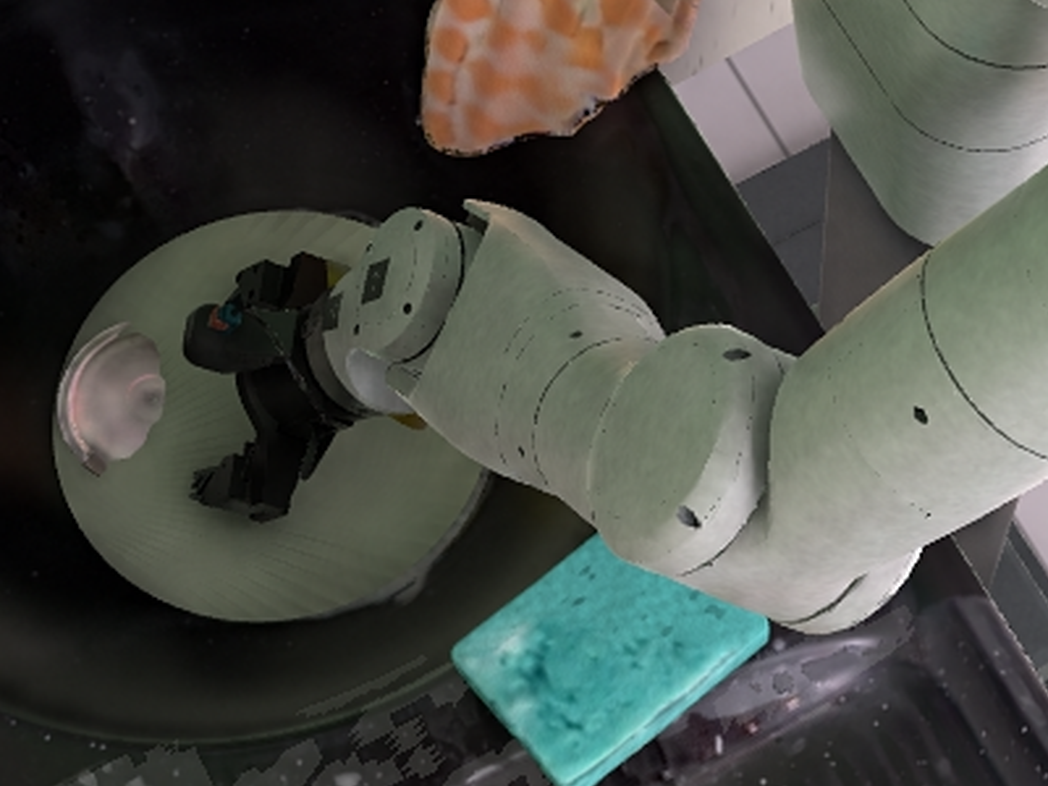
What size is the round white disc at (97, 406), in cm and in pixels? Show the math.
Actual size ≈ 6.9 cm
Opposite edges: (62, 433), (159, 361)
Size in the image = √((159 − 62)² + (433 − 361)²) = 121 px
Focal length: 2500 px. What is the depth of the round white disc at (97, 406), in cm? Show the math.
Distance from the camera = focal length × actual size / size in the image = 2500 × 6.9 / 121 = 142.6 cm
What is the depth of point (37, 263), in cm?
145.1
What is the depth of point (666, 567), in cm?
95.8
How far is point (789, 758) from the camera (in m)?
1.24
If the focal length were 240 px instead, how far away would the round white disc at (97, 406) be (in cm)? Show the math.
Distance from the camera = focal length × actual size / size in the image = 240 × 6.9 / 121 = 13.7 cm
